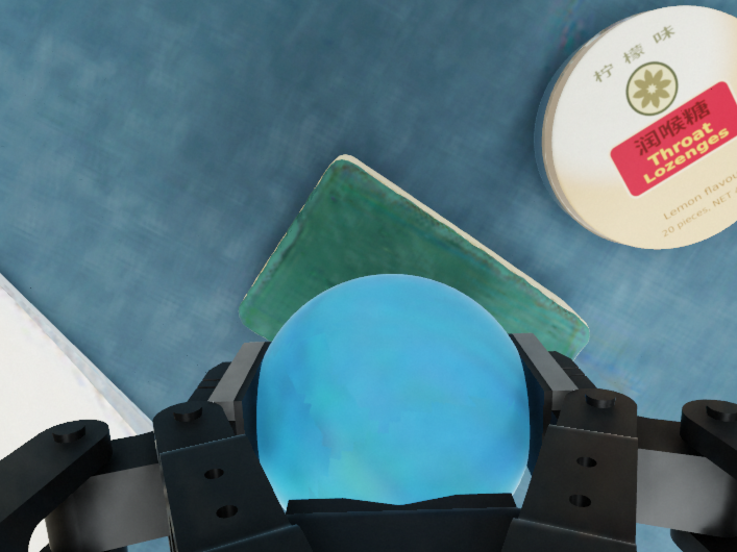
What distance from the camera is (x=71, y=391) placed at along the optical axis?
0.237 metres

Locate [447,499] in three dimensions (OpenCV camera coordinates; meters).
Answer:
(0.011, 0.031, 0.082)

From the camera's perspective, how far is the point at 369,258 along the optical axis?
0.661 ft

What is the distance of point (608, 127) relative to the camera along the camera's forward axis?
194 millimetres

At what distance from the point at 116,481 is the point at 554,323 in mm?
152

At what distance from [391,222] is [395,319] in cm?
8.6

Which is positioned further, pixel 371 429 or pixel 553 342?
pixel 553 342

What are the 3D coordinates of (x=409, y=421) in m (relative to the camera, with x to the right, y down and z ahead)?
(0.007, 0.026, 0.108)

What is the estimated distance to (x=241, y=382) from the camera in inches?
4.79

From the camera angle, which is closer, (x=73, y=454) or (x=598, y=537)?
(x=598, y=537)

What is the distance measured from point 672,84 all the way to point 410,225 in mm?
94

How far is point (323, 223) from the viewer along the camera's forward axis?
0.199m

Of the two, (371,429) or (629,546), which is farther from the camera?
(371,429)

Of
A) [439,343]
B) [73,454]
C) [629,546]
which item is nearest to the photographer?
[629,546]

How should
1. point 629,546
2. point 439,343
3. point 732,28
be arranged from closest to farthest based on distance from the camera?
1. point 629,546
2. point 439,343
3. point 732,28

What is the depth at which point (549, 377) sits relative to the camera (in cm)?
11.9

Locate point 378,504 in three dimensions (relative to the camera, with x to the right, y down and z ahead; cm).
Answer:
(0.1, 3.1, 8.2)

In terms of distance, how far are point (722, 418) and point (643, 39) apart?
0.136 meters

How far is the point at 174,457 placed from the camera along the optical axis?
0.082 metres

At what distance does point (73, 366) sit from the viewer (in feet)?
0.772

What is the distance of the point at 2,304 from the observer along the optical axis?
0.231m

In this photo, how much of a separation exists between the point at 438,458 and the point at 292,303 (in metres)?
0.106

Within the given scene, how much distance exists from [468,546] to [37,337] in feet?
0.704
